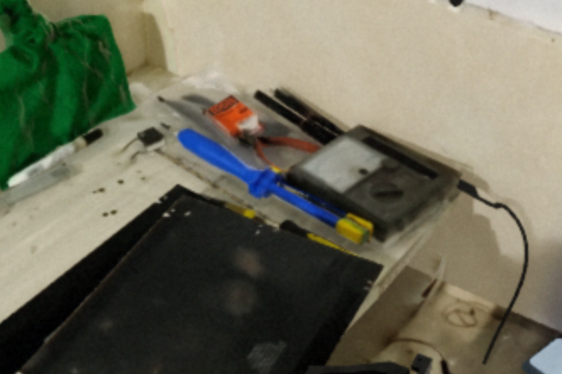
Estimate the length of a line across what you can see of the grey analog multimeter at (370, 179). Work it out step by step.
Real span ~ 15.7 cm
Edge pixels: (321, 147), (426, 215)
Span in pixels = sqrt((426 - 321)**2 + (215 - 147)**2) = 125 px
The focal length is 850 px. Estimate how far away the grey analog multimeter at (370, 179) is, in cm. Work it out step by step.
Distance = focal length * real span / span in pixels = 850 * 15.7 / 125 = 106.8 cm
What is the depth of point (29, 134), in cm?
104.2
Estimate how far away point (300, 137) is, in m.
1.11
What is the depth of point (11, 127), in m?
0.99
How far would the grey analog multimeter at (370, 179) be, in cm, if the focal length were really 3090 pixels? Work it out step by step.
Distance = focal length * real span / span in pixels = 3090 * 15.7 / 125 = 388.1 cm
